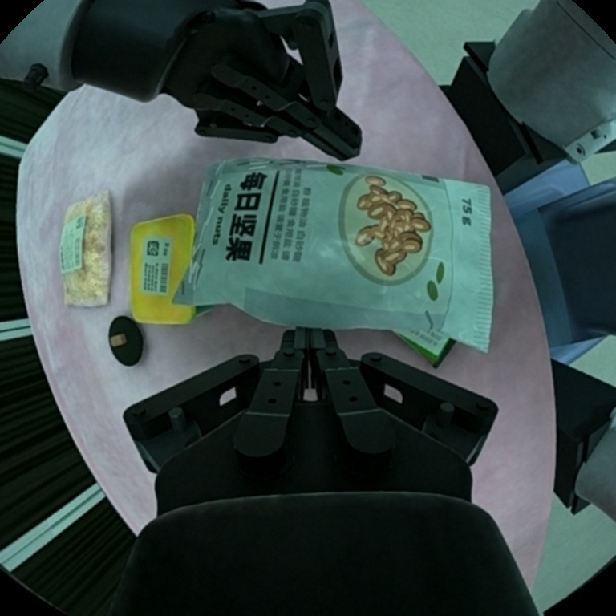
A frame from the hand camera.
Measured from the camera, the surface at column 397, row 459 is 6.1cm away.
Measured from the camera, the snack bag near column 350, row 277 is 12.7cm away.
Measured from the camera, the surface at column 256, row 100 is 12.3cm away.
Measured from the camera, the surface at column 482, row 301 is 14.9cm away.
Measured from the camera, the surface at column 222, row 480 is 5.5cm away.
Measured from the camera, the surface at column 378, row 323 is 14.3cm away.
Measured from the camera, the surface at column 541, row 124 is 17.0cm away.
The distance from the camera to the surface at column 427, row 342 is 22.4cm.
